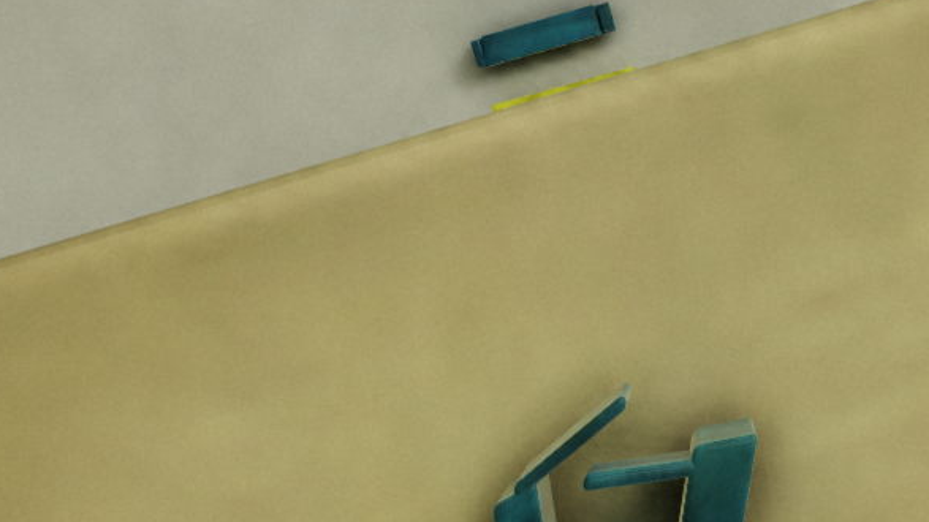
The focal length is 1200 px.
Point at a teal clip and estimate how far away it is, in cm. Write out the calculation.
Position in the image: (515, 45)
Edge pixels: (473, 55), (612, 15)
Size in the image = √((612 - 473)² + (55 - 15)²) = 145 px
True size ≈ 6.2 cm
Distance = focal length · true size / size in the image = 1200 · 6.2 / 145 = 51.3 cm
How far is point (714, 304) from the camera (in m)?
0.13
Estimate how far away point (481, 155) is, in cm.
12.7
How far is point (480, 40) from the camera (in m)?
0.52
